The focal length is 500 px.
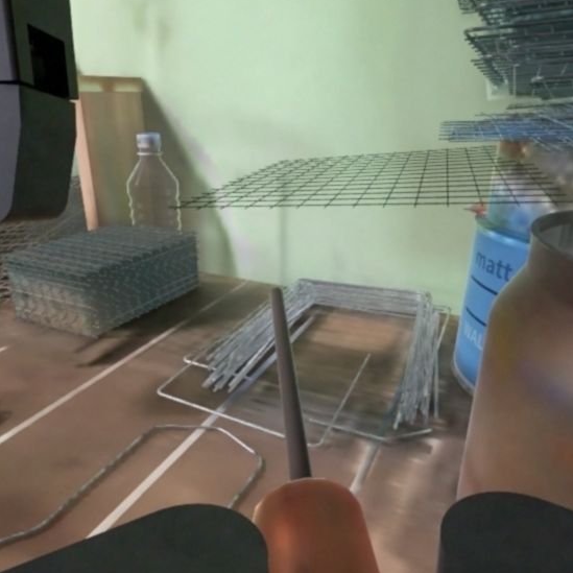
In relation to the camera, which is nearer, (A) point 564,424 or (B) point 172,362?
(A) point 564,424

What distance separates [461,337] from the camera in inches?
12.97

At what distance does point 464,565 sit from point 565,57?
0.243 meters

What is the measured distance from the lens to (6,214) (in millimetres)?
207

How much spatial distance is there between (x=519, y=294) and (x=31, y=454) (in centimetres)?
24.9

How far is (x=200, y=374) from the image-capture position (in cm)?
34.0

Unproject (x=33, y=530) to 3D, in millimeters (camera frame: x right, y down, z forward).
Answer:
(-109, 106, 213)

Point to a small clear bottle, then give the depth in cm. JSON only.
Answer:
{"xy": [145, 198], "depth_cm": 47.8}

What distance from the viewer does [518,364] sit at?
159 millimetres

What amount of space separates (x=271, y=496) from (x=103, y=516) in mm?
148

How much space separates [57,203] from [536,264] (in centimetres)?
20.4

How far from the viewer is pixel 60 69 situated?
224mm

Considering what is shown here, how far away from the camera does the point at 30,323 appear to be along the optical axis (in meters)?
0.414

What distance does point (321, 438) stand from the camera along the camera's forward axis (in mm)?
275

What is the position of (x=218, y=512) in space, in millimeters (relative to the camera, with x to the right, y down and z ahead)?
(-11, 37, 80)

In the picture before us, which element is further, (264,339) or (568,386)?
(264,339)

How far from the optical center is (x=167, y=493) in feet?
0.775

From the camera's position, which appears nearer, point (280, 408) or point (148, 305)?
point (280, 408)
